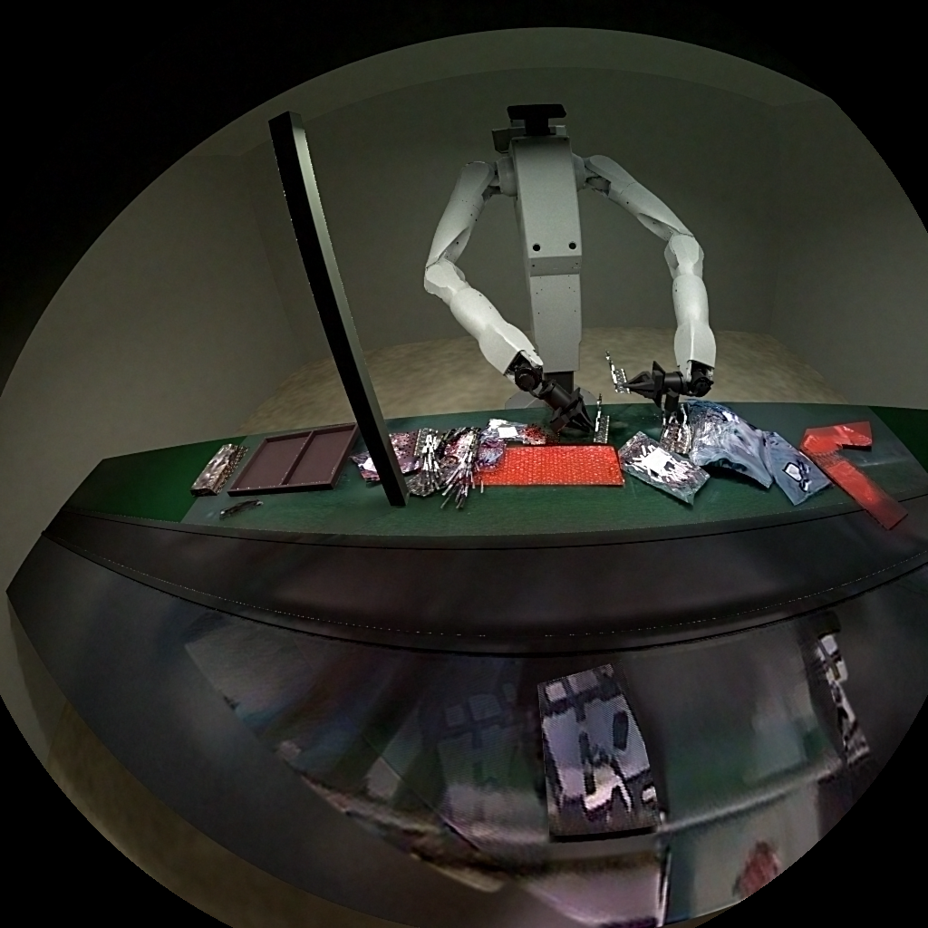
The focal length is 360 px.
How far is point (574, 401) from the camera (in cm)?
83.1
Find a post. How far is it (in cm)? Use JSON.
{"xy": [314, 248], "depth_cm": 46.1}
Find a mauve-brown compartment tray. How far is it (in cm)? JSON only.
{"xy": [285, 459], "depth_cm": 106.1}
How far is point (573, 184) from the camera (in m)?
0.837
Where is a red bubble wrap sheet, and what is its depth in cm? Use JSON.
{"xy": [596, 459], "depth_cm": 82.9}
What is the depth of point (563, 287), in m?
1.123
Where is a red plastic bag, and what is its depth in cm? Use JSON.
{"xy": [834, 459], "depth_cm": 62.7}
